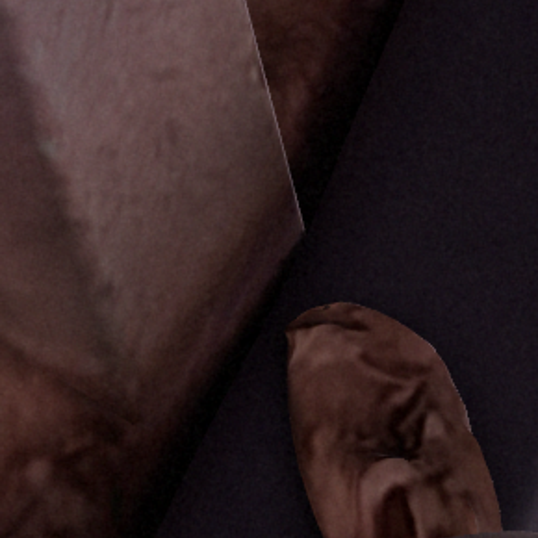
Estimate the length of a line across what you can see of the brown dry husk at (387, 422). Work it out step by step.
True size ~ 4.3 cm
Edge pixels: (293, 442), (465, 407)
Size in pixels = sqrt((465 - 293)**2 + (442 - 407)**2) = 176 px
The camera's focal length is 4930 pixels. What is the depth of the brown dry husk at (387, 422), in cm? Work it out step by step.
Distance from the camera = focal length * true size / size in pixels = 4930 * 4.3 / 176 = 120.4 cm
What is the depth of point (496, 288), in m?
1.232
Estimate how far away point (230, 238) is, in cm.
120.8
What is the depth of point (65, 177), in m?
1.131
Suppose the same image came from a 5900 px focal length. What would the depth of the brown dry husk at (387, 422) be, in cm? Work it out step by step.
Distance from the camera = focal length * true size / size in pixels = 5900 * 4.3 / 176 = 144.1 cm
